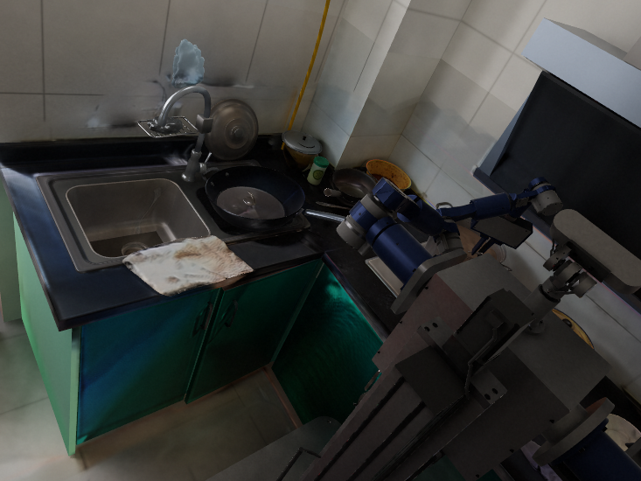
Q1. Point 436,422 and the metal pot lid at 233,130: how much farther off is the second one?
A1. 0.98 m.

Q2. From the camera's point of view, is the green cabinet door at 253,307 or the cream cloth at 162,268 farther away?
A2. The green cabinet door.

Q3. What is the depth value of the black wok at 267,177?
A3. 1.71 m.

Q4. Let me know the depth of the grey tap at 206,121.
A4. 1.44 m.

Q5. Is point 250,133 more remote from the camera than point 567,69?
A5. Yes.

